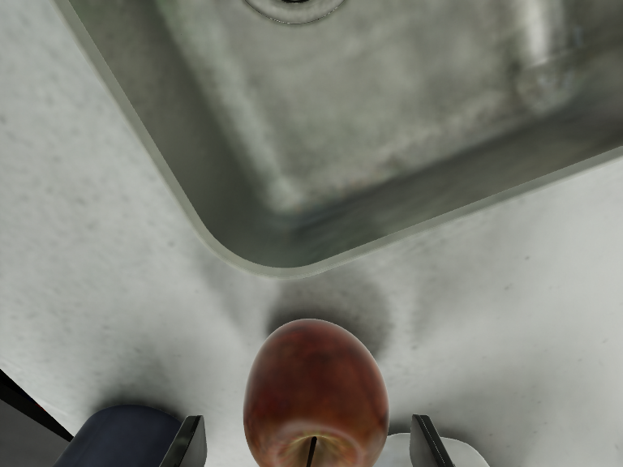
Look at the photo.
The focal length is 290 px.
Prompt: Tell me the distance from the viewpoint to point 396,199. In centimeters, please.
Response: Approximately 21.0 cm.

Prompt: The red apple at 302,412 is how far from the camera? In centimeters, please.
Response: About 10.4 cm from the camera.

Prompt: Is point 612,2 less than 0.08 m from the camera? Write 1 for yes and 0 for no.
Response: 0

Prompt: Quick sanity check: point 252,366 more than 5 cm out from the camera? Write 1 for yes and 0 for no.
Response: 1

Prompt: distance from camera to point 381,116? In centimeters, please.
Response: Approximately 25.8 cm.

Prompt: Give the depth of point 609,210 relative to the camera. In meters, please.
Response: Approximately 0.131 m.

